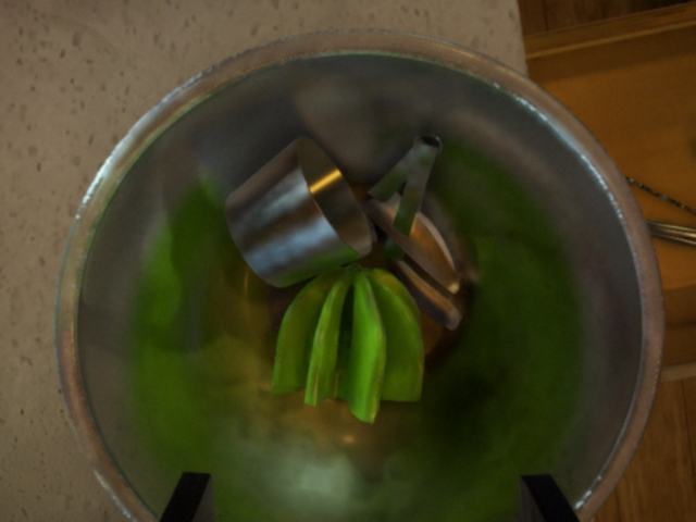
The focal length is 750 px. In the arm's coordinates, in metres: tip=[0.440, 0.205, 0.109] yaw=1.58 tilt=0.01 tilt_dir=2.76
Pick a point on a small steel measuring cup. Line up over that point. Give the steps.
Small steel measuring cup: at (278, 214)
Spot straight below the gripper: (360, 379)
Offset right in the image ≈ -0.028 m
Offset up in the image ≈ 0.060 m
Image right, in the arm's axes = (cos(yaw), sin(yaw)) = (cos(1.58), sin(1.58)) = (-0.009, 1.000)
Image up, in the arm's axes = (-sin(yaw), cos(yaw)) = (-1.000, -0.009)
Move = offset right × image right + offset up × image up = -0.028 × (-0.009, 1.000) + 0.060 × (-1.000, -0.009) = (-0.060, -0.029) m
Goal = tip + move = (0.440, 0.205) + (-0.060, -0.029) = (0.380, 0.176) m
Length of the move = √((-0.060)² + (-0.029)²) = 0.067 m
Lined up already (within 0.02 m)? 0.067 ≥ 0.02, so no
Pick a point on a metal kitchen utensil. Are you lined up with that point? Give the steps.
Metal kitchen utensil: at (386, 203)
Spot straight below the gripper: (360, 379)
Offset right in the image ≈ 0.011 m
Offset up in the image ≈ 0.060 m
Image right, in the arm's axes = (cos(yaw), sin(yaw)) = (cos(1.58), sin(1.58)) = (-0.009, 1.000)
Image up, in the arm's axes = (-sin(yaw), cos(yaw)) = (-1.000, -0.009)
Move = offset right × image right + offset up × image up = 0.011 × (-0.009, 1.000) + 0.060 × (-1.000, -0.009) = (-0.060, 0.010) m
Goal = tip + move = (0.440, 0.205) + (-0.060, 0.010) = (0.380, 0.215) m
Length of the move = √((-0.060)² + 0.010²) = 0.061 m
Lined up (within 0.02 m)? 0.061 ≥ 0.02, so no
